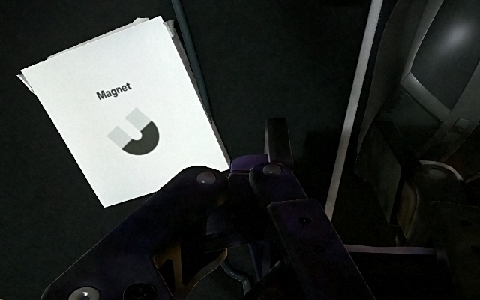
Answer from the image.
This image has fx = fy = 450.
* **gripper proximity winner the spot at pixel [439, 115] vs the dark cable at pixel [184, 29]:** The spot at pixel [439, 115]
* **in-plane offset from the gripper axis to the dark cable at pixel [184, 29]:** 63 millimeters to the left and 25 millimeters up
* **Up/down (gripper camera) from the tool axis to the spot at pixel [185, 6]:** Up
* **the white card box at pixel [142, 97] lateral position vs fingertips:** 87 millimeters to the left
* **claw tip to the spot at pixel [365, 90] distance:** 69 millimeters
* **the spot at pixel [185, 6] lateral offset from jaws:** 63 millimeters to the left
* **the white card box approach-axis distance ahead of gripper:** 69 millimeters
